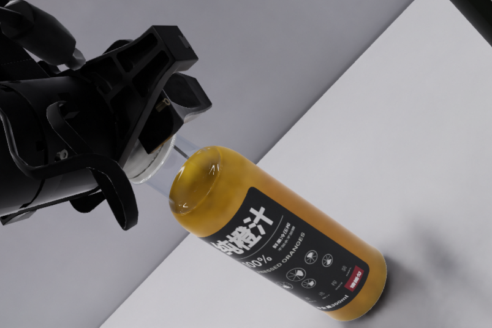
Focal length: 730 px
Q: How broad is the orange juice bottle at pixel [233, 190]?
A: 5.2 cm or so.
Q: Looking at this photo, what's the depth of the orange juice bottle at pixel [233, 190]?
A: The camera is 39.4 cm from the orange juice bottle at pixel [233, 190].
